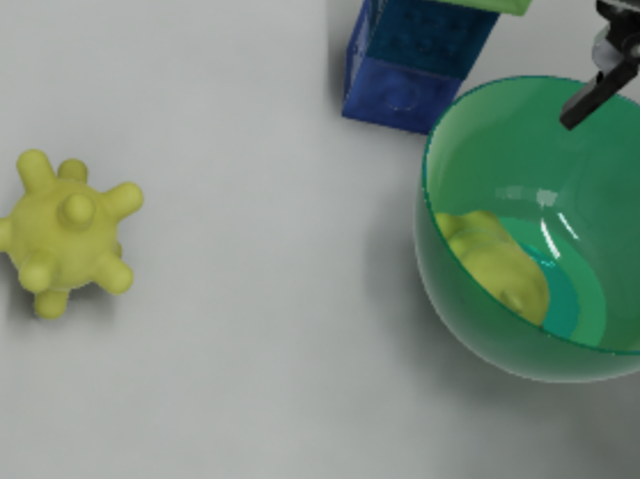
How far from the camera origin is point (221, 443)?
511 mm

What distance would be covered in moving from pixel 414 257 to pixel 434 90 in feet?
0.30

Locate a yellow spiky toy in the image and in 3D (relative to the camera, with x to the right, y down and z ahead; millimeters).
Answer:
[81,244], at (-102, 2, 490)

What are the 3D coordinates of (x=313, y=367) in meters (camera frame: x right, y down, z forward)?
(-0.004, 0.059, 0.542)

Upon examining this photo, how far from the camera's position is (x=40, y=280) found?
476mm

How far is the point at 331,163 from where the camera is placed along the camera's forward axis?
0.61 metres

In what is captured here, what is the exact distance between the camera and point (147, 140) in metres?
0.59

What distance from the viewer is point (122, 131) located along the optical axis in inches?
23.18

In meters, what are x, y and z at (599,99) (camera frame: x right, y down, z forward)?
(0.111, -0.056, 0.462)

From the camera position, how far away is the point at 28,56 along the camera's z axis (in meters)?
0.60

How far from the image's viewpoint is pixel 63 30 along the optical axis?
0.62 m

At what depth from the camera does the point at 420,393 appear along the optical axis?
1.801 ft

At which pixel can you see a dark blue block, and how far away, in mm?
[407,19], 562 mm
